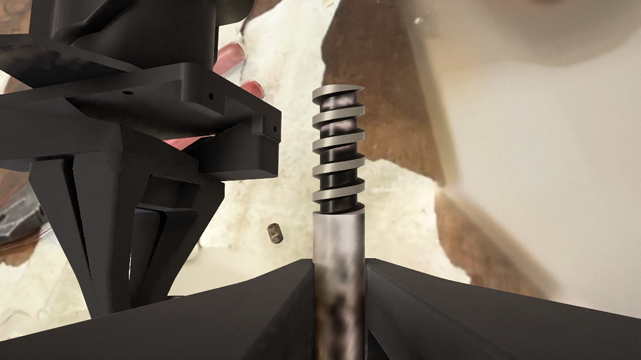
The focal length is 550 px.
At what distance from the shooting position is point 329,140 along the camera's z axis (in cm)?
8.3

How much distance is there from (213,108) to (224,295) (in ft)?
0.464

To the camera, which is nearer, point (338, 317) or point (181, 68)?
point (338, 317)

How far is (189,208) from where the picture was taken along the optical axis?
22.4 cm

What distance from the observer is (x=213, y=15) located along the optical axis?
232 millimetres

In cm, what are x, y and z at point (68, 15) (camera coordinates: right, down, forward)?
(-9.3, -6.1, 20.1)

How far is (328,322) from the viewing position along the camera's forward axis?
84mm

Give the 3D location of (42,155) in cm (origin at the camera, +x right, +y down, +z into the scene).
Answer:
(-10.0, -0.9, 19.7)

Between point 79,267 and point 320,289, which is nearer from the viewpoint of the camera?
point 320,289

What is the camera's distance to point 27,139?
20.5 cm

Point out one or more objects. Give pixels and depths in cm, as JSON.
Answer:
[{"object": "rotor shaft", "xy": [338, 323], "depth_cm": 8.4}]

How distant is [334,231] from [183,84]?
112 mm

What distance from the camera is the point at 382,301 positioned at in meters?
0.069

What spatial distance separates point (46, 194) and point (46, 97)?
0.120 ft

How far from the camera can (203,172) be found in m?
0.225

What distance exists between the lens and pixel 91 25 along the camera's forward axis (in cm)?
19.9

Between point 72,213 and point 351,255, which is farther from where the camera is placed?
point 72,213

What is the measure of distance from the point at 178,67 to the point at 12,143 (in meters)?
0.079
